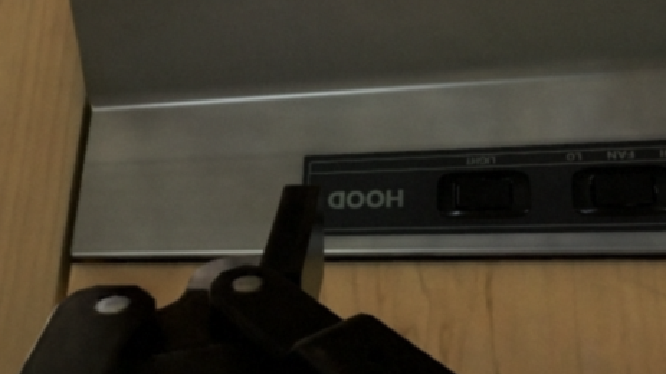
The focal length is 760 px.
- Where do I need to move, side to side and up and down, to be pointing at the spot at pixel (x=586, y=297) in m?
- right: 0.035 m and down: 0.061 m
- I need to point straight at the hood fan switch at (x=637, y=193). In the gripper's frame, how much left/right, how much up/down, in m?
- right: 0.051 m and down: 0.028 m
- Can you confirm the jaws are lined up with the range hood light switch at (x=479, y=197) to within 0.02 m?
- no
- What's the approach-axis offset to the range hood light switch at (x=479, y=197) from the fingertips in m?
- ~0.083 m
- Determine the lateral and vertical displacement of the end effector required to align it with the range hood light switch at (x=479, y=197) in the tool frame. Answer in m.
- right: 0.001 m and down: 0.035 m
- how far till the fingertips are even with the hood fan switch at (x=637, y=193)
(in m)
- ~0.072 m
